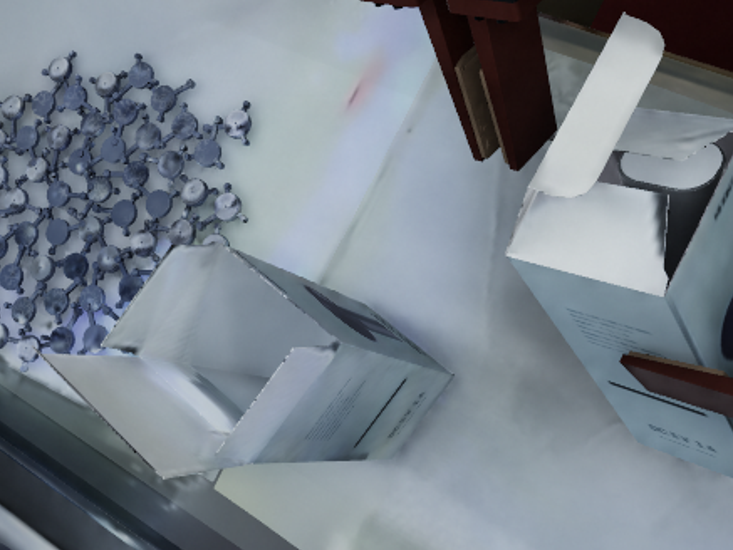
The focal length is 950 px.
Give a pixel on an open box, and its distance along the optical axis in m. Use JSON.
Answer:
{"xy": [230, 396], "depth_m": 0.432}

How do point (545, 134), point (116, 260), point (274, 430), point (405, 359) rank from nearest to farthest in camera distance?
point (545, 134)
point (274, 430)
point (405, 359)
point (116, 260)

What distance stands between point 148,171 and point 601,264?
37.8 centimetres

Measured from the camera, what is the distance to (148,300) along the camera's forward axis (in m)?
0.372

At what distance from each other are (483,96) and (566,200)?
0.047 metres

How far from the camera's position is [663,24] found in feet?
3.450

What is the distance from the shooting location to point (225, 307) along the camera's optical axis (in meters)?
0.427

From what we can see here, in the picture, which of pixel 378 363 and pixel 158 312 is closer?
pixel 158 312

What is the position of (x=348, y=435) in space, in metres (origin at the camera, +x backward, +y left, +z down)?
(-0.444, 0.009, 0.075)

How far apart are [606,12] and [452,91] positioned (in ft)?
2.715

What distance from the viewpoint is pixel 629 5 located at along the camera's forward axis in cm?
106.7

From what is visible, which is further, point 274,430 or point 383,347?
point 383,347

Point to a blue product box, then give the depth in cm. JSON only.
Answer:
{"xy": [584, 232], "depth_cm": 32.6}

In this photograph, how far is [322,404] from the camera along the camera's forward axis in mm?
391

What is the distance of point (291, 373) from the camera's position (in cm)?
34.7

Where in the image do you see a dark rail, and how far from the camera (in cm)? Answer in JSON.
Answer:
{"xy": [145, 535], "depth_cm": 56.1}

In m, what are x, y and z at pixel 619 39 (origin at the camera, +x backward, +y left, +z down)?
(-0.303, -0.079, -0.074)

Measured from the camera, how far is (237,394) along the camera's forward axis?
441 millimetres

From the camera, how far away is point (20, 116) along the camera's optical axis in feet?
2.182

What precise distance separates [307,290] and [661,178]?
169 millimetres
